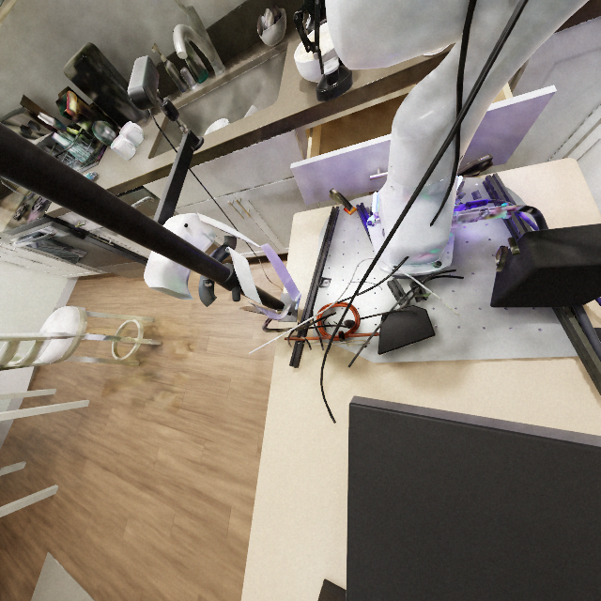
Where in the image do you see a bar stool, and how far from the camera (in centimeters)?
[5, 337], 102.6 centimeters

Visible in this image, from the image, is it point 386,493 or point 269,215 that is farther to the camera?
point 269,215

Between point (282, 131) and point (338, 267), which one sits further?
point (282, 131)

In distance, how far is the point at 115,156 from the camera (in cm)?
107.0

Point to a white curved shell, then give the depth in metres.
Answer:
(184, 224), 0.333 metres

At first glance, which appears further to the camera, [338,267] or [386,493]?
[338,267]

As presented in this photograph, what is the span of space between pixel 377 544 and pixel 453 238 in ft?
1.803

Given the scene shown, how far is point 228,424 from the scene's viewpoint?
4.390 feet

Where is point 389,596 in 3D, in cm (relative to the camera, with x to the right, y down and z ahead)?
(12.4, 41.2, 25.4)

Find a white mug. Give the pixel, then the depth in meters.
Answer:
[131, 130], 0.938 meters

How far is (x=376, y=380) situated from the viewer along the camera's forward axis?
41.1cm

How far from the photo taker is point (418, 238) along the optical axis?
34.8cm

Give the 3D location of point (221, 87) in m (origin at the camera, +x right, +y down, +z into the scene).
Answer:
(-0.394, -1.055, 0.905)

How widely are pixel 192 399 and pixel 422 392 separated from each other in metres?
1.722

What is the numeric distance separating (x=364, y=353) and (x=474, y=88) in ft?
1.331

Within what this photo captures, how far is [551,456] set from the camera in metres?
0.241

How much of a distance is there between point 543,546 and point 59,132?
7.519ft

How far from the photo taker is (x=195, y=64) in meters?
0.881

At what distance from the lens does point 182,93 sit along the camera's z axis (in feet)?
3.252

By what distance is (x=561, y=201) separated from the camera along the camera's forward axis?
0.391 metres
